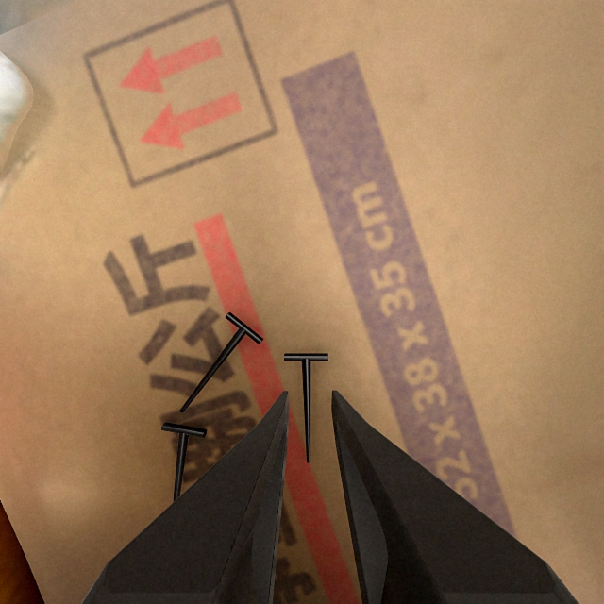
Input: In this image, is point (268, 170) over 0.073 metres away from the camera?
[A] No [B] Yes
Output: B
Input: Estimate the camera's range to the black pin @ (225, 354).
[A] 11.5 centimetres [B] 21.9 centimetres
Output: A
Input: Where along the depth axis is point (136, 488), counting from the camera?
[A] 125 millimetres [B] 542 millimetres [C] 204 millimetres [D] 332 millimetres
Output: A
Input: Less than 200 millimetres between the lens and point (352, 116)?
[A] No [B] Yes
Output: B
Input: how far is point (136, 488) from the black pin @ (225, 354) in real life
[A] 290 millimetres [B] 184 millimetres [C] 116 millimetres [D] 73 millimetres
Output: C
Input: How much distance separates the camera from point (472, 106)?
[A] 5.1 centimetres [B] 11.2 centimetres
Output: B
